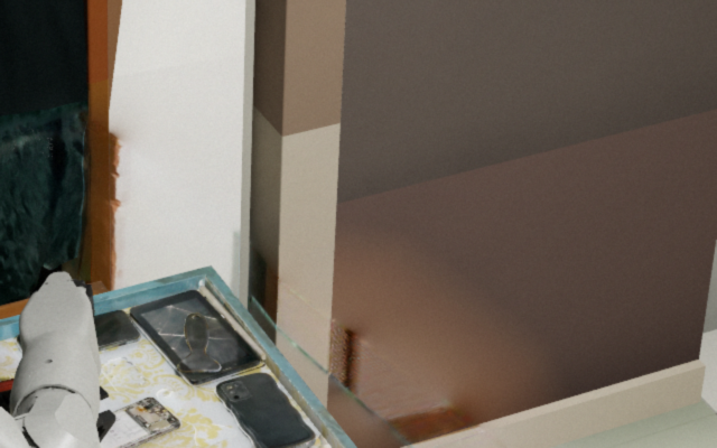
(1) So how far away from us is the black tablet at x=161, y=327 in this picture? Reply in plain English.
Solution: Around 12.2 ft.
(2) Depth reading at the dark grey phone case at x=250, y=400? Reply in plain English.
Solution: The dark grey phone case at x=250, y=400 sits about 11.7 ft away.
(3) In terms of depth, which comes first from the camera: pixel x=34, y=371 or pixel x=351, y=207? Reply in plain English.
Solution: It looks like pixel x=34, y=371 is nearer.
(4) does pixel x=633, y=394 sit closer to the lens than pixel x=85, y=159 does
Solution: no
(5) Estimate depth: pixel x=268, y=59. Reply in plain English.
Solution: Pixel x=268, y=59 sits about 12.1 ft away.
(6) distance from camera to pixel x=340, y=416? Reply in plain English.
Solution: About 13.3 ft from the camera.
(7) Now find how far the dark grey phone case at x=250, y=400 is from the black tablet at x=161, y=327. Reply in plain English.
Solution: About 0.7 ft.
